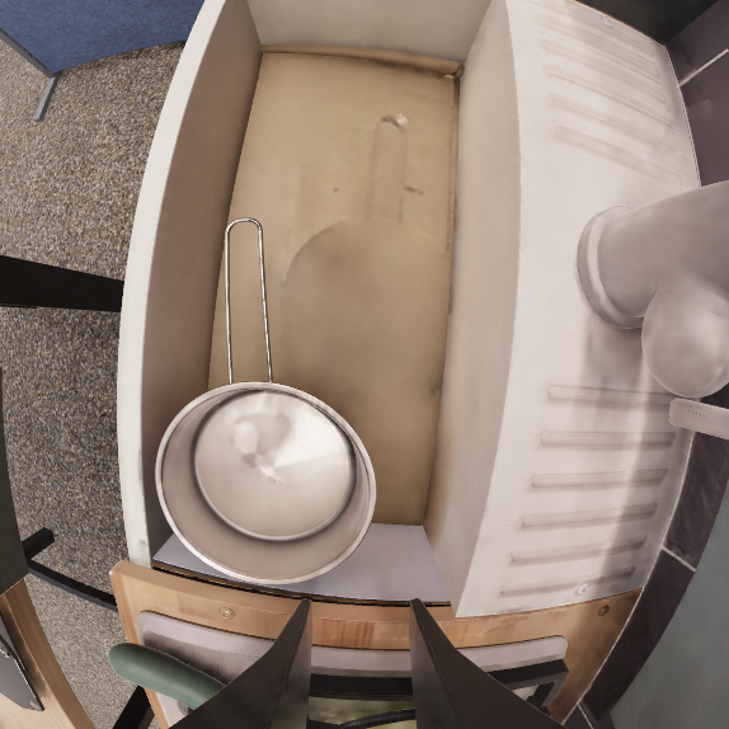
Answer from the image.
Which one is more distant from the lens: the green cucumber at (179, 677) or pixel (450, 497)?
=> Pixel (450, 497).
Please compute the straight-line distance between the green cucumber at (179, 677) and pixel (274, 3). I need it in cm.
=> 36.1 cm.
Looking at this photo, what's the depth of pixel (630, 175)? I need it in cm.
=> 12.7 cm.
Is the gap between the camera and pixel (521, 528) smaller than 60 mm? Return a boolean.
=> False
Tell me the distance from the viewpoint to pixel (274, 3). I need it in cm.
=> 15.2 cm.
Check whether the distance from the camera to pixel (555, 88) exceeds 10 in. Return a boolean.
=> False
